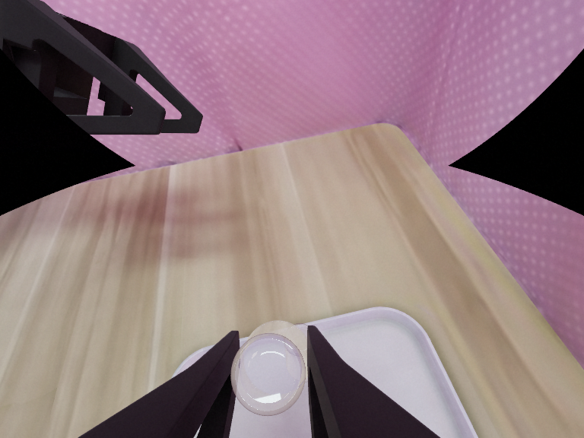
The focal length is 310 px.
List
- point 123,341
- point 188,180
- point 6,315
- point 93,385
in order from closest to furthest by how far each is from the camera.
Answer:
1. point 93,385
2. point 123,341
3. point 6,315
4. point 188,180

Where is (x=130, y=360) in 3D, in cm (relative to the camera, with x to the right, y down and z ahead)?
(-14.9, 13.1, 28.9)

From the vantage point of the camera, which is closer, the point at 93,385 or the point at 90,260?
the point at 93,385

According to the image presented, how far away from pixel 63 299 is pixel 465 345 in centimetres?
40.3

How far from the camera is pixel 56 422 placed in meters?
0.262

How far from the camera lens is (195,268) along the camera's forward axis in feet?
1.144

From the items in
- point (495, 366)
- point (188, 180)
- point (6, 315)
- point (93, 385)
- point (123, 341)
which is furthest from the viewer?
point (188, 180)

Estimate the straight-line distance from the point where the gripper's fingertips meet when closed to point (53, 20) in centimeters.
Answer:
17.7

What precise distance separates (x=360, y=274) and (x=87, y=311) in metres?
0.287

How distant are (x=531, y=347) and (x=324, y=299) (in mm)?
176

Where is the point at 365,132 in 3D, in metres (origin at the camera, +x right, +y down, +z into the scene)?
(0.113, -0.132, 0.481)

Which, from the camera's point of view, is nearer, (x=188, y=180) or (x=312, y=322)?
(x=312, y=322)

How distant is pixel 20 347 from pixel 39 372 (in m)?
0.041

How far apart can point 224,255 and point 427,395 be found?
23.4cm

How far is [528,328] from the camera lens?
0.271 meters

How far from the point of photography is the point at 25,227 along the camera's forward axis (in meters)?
0.422

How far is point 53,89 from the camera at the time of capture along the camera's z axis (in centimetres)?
16.9

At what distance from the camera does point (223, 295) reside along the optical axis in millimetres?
323

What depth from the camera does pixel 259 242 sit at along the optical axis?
36.4cm

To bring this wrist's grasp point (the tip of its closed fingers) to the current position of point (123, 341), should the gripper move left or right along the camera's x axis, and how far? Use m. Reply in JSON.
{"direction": "left", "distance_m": 0.155}

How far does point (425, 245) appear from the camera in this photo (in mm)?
337

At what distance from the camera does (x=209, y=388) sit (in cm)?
8.3

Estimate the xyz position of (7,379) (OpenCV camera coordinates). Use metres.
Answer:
(-0.263, 0.149, 0.290)

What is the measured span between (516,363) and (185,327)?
0.291 metres

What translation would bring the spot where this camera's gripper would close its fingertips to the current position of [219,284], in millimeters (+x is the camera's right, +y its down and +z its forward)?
(-70, 22, 210)

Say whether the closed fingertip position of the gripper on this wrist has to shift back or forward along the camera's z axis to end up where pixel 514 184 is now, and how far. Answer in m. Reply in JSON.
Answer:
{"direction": "back", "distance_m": 0.107}

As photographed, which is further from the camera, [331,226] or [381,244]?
[331,226]
